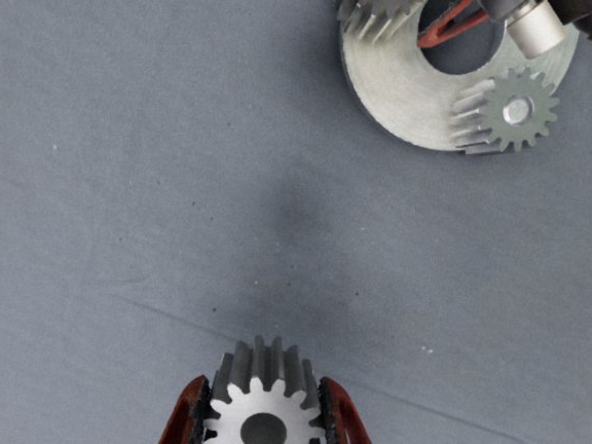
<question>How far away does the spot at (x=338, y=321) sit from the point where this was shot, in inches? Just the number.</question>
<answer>7.9</answer>
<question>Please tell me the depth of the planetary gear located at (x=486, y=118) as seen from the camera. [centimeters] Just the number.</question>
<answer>15.6</answer>
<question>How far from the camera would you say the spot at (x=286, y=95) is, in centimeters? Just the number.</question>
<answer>17.2</answer>
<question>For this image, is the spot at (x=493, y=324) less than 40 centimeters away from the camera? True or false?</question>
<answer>True</answer>
